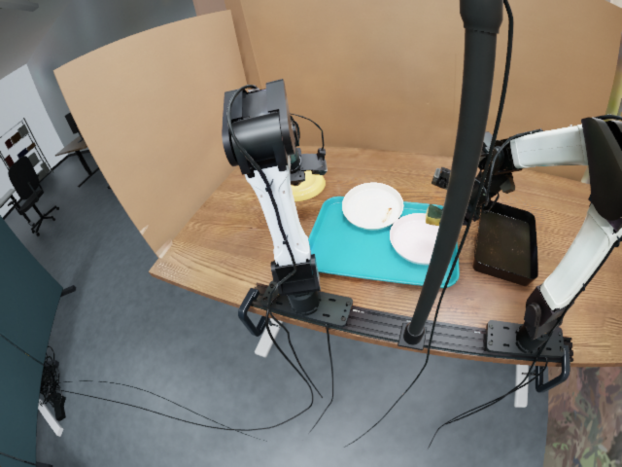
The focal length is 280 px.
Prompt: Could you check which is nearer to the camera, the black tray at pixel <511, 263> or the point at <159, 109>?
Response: The black tray at pixel <511, 263>.

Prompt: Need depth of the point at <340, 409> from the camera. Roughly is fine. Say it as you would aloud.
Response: One hundred five centimetres.

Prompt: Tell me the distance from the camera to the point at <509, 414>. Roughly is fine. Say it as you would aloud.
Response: Eighty-three centimetres.

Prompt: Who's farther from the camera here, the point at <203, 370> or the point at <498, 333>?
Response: The point at <203, 370>.

